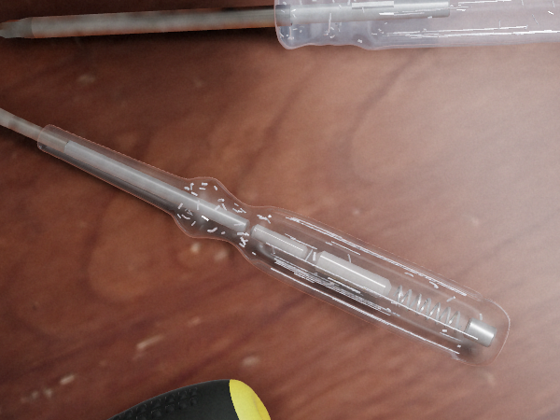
**From where the camera sits, does the small clear handled screwdriver at <339, 259> lie nearer than the point at <198, 51>?**
yes

**From the camera, how far is the point at <167, 148>? Give it in centimeters. Just the number.**
19.5

**How far away does the point at <476, 218> sit from the point where this was shot? Give it in centimeters. Just the number.**
18.5

